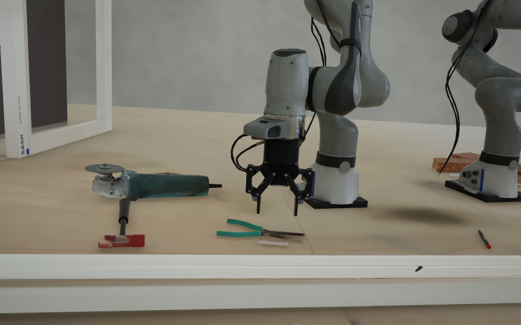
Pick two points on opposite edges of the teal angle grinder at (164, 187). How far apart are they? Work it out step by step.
Real size ≈ 31.6 cm
Endpoints: (94, 179), (207, 193)
Size in the image = √((207 - 94)² + (193 - 179)²) = 114 px
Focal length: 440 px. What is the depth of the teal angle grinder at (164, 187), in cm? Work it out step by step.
Distance = focal length · real size / size in the image = 440 · 31.6 / 114 = 122.0 cm
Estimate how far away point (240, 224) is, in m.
1.073
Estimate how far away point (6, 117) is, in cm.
159.0
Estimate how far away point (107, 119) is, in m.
2.360
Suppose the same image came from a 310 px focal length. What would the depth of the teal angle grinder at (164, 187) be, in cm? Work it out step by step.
Distance = focal length · real size / size in the image = 310 · 31.6 / 114 = 85.9 cm
